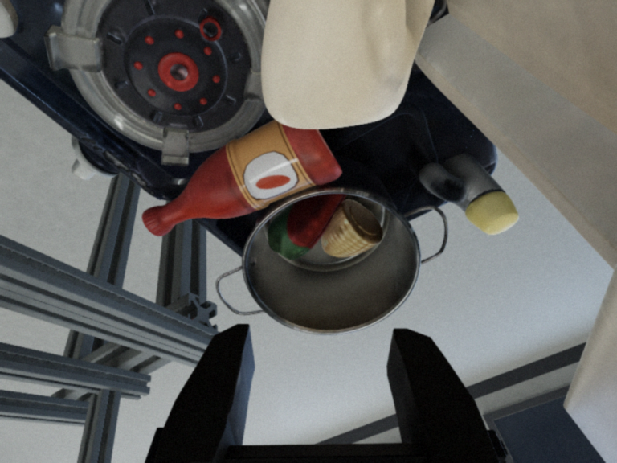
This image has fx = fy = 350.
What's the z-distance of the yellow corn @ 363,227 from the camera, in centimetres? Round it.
21 centimetres
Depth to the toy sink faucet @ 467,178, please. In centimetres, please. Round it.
20 centimetres
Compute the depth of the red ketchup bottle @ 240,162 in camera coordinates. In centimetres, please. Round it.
16 centimetres
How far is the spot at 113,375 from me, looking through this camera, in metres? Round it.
0.35 metres
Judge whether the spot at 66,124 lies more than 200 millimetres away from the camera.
nope
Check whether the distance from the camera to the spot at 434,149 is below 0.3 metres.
yep
